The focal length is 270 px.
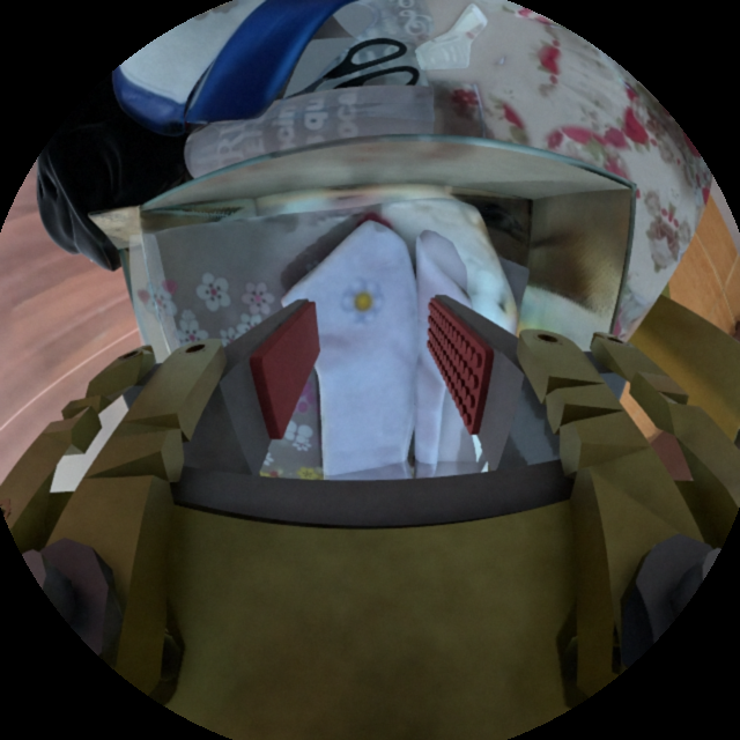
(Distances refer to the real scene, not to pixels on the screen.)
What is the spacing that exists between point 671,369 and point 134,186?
755 mm

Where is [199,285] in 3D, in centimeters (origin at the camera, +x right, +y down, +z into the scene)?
(-10.3, -5.1, 13.6)

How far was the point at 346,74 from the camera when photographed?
125 mm

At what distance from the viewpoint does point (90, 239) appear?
0.524ft

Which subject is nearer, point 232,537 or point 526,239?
point 232,537

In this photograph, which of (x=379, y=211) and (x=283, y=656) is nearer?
(x=283, y=656)

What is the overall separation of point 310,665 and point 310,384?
0.660 feet

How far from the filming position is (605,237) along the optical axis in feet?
0.240

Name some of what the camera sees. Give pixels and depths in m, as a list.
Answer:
- translucent strip [424, 66]: 0.111 m
- black scissors [352, 67]: 0.118 m

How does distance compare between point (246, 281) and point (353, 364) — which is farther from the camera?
point (353, 364)

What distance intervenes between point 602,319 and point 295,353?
11.9cm

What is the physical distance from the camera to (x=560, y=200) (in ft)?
0.357

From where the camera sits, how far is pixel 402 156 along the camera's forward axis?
0.086 metres

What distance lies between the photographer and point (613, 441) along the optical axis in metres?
0.017

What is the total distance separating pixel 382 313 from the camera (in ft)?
0.558

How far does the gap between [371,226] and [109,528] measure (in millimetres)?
166

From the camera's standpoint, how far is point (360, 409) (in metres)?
0.197

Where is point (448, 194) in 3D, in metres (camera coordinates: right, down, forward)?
(0.058, -0.130, 0.167)
